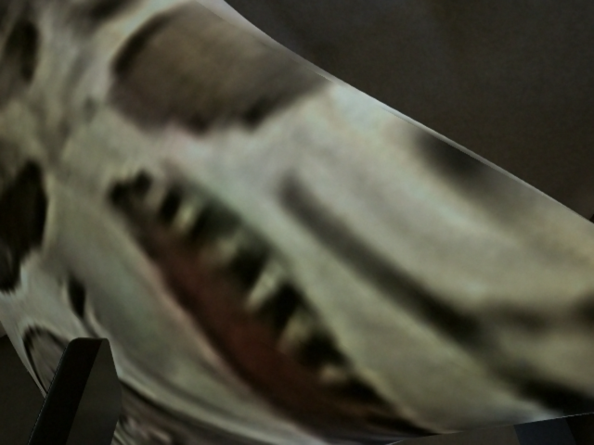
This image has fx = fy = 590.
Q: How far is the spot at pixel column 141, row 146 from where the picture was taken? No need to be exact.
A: 13 centimeters
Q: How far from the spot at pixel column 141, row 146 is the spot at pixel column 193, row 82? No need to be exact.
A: 2 centimeters
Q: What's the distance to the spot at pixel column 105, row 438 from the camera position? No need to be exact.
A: 12 centimeters
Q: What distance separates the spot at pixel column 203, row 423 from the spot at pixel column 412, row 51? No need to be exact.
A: 30 centimeters
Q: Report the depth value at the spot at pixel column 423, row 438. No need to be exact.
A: 40 centimeters
